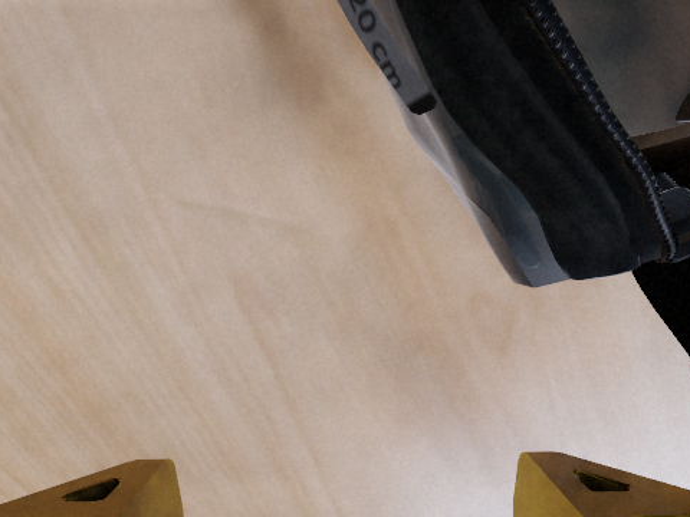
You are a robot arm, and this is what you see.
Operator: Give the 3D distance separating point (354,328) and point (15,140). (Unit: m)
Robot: 0.10
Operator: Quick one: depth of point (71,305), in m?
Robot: 0.16
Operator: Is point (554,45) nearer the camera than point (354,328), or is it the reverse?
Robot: point (554,45)
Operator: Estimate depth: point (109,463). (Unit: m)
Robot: 0.19
